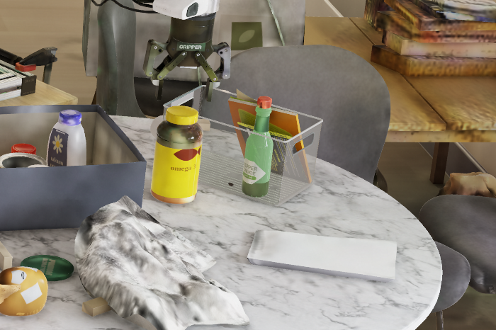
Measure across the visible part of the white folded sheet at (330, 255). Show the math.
Actual span ~ 24.1 cm
Edges: (250, 247), (395, 262)
Span in the image = sqrt((395 - 250)**2 + (262 - 247)**2) = 146 px
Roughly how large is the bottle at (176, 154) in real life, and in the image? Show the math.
Actual span ~ 14.2 cm
Edges: (172, 203), (180, 124)
Span in the image = sqrt((180 - 172)**2 + (203 - 124)**2) = 79 px
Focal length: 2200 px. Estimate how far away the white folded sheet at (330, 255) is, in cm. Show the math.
Depth = focal length * actual span / span in the image = 2200 * 24.1 / 146 = 363.2 cm
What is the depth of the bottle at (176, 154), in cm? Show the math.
Depth = focal length * actual span / span in the image = 2200 * 14.2 / 79 = 395.4 cm
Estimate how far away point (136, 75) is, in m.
5.215
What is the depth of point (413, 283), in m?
3.610
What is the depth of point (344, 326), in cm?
343.5
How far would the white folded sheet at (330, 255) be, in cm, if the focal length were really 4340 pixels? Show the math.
Depth = focal length * actual span / span in the image = 4340 * 24.1 / 146 = 716.4 cm
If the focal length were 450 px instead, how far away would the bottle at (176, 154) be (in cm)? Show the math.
Depth = focal length * actual span / span in the image = 450 * 14.2 / 79 = 80.9 cm
